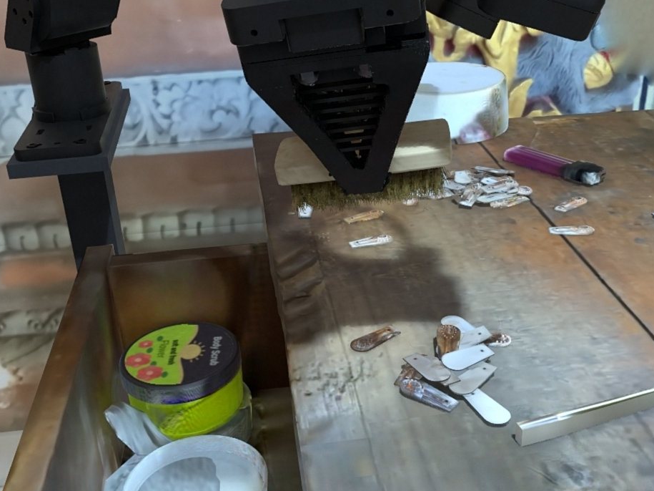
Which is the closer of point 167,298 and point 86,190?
point 167,298

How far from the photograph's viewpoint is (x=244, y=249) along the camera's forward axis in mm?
646

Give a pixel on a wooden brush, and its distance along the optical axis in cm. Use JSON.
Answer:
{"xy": [307, 184], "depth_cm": 36.4}

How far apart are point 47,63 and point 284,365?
32.7 cm

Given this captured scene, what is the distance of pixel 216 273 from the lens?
0.641 m

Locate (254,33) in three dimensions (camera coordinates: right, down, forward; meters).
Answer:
(-0.024, -0.070, 0.278)

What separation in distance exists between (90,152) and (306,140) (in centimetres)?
40.1

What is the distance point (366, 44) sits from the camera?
289 mm

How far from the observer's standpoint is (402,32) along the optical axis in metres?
0.292

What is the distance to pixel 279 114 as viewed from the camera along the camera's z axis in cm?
31.6

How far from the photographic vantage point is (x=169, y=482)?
55.0cm

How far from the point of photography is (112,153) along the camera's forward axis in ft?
2.336

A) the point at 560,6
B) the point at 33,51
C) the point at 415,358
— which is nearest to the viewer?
the point at 560,6

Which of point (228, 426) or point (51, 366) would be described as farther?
point (228, 426)

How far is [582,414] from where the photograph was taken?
0.347m

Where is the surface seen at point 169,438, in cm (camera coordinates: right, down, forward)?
(-11.2, 13.7, 59.3)

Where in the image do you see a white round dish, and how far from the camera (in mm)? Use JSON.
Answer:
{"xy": [231, 457], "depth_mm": 570}

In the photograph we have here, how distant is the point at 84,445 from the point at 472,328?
0.252 metres

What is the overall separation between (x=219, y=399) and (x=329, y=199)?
27.3 cm
